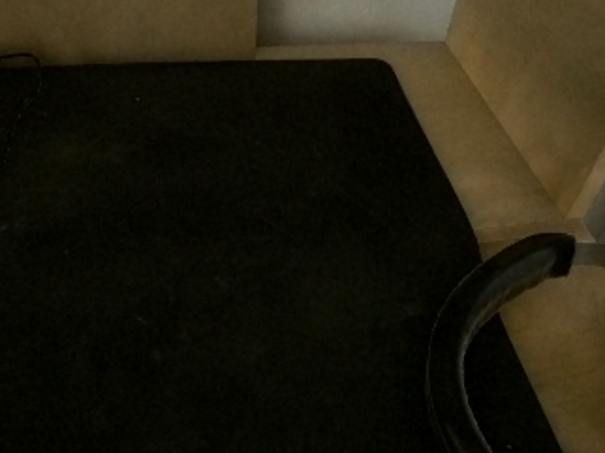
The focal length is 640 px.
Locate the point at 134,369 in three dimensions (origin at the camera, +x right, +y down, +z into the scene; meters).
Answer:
(-0.097, 0.083, 0.368)

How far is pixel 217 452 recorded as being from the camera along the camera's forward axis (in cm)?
33.7

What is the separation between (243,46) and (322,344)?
0.971 feet

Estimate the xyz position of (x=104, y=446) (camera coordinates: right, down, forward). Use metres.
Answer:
(-0.105, 0.117, 0.335)

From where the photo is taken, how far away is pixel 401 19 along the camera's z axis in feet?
2.143

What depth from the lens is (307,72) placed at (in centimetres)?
57.0

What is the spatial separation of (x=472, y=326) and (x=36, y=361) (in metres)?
0.252

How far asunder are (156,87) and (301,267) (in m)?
0.218

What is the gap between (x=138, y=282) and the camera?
395 millimetres

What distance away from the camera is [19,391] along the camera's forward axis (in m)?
0.353

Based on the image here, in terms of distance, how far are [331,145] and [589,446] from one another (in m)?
0.279

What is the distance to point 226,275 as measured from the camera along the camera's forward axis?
0.405 m

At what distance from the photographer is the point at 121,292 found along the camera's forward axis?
392 mm

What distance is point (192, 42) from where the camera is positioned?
21.78 inches

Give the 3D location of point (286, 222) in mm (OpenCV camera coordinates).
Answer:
(-10, -2, 436)

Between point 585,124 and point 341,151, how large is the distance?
0.177 metres

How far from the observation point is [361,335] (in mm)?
397
